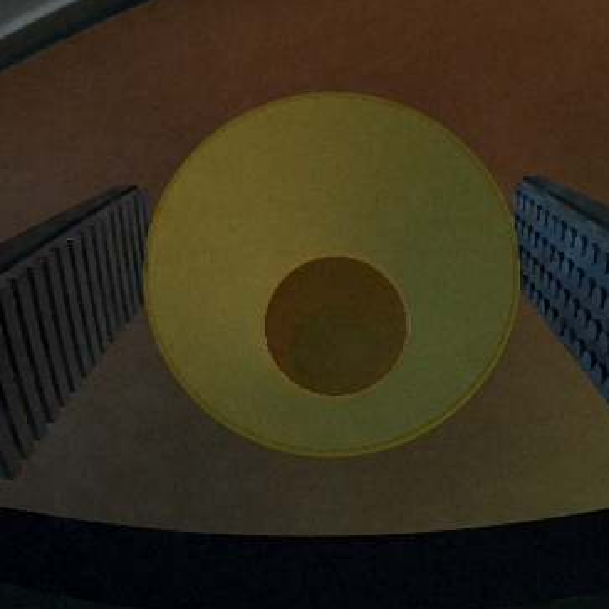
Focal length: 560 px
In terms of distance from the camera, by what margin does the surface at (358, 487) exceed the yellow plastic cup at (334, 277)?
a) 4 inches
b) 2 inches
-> a
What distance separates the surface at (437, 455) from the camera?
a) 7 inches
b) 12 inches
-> b
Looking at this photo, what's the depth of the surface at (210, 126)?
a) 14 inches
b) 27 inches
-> a
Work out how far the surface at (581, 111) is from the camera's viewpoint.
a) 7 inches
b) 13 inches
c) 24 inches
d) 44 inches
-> b
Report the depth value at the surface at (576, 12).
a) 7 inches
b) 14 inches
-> b
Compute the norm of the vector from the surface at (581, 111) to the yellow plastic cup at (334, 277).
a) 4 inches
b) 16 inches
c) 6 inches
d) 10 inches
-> d
